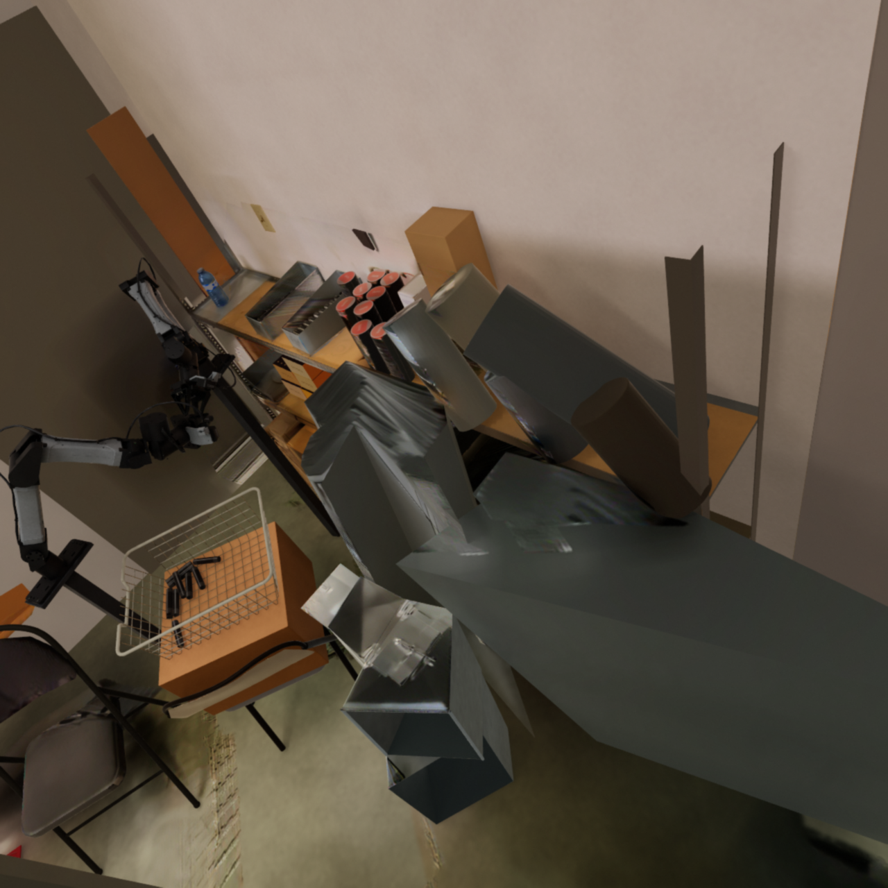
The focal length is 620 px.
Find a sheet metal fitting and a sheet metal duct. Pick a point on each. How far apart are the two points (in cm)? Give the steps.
Sheet metal fitting: pixel (447, 724), depth ≈ 177.2 cm
Sheet metal duct: pixel (356, 613), depth ≈ 174.7 cm
Offset in the image plane ≈ 41.4 cm
Depth offset = 177.2 - 174.7 = 2.5 cm
Distance = √(offset in the image plane² + depth offset²) = √(41.4² + 2.5²) = 41.5 cm
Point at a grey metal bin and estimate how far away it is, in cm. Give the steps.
Location: (311, 343)
Opposite edges: (308, 299), (340, 330)
Size in the image = √((340 - 308)² + (330 - 299)²) = 45 px
Real size ≈ 15.6 cm
Depth = focal length × real size / size in the image = 620 × 15.6 / 45 = 214.9 cm
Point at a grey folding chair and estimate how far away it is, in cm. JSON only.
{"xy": [71, 762], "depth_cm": 211.3}
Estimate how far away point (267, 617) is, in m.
1.844
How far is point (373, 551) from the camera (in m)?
1.794
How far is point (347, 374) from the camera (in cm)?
180.0
